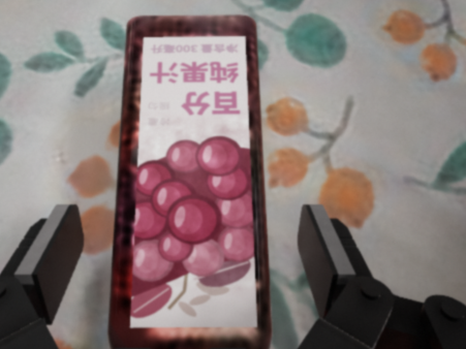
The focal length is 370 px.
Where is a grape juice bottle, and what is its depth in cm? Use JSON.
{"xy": [207, 283], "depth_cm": 12.2}
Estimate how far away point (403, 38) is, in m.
0.214
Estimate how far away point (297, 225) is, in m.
0.184
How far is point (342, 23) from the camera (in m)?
0.217
